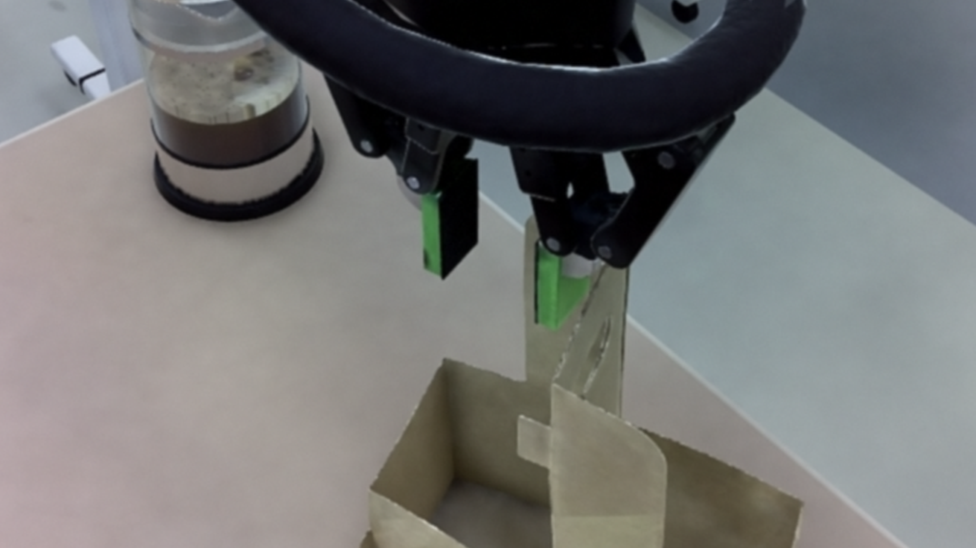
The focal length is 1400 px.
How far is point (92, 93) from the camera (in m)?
2.22
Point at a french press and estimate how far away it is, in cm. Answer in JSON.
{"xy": [251, 137], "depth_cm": 80.4}
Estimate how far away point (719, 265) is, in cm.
205.0
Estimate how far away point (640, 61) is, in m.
0.39
